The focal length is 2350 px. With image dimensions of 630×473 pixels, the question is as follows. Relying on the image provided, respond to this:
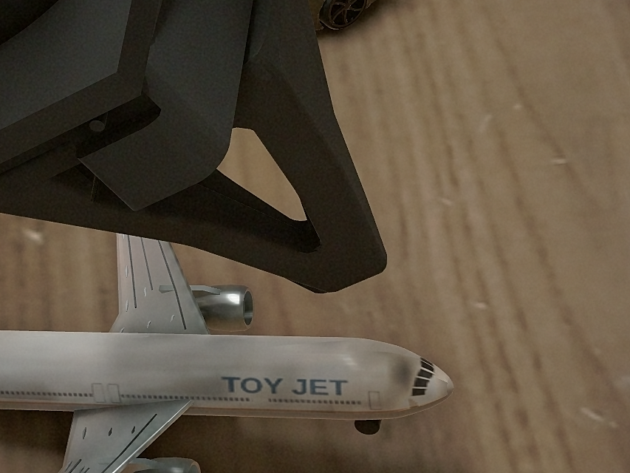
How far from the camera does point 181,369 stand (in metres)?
0.500

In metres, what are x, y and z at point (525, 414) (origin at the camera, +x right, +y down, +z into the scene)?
(0.047, 0.040, 0.521)

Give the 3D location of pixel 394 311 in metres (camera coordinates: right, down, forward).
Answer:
(0.018, 0.017, 0.545)

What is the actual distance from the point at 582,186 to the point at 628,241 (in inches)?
0.84

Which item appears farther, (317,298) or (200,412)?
(317,298)

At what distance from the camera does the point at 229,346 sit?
499mm

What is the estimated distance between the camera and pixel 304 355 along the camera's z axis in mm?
493

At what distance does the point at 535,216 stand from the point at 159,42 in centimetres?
20.7

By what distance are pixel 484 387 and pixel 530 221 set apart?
0.054 m

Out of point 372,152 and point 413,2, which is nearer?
point 372,152

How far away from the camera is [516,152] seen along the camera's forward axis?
58.1 cm

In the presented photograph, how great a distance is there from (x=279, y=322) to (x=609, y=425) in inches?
3.17

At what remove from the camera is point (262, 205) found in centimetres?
46.1

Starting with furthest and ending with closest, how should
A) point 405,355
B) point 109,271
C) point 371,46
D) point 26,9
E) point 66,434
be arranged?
point 371,46 > point 109,271 > point 66,434 > point 405,355 > point 26,9

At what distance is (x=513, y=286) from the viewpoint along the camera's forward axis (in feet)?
1.801

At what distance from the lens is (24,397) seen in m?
0.512

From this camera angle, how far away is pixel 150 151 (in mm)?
375
